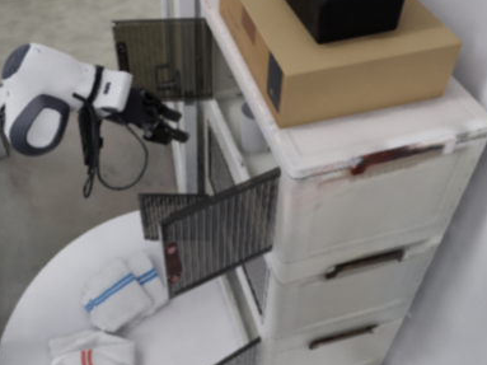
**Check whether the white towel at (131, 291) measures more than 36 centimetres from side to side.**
Nope.

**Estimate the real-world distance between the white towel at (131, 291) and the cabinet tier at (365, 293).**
They're about 64.4 centimetres apart.

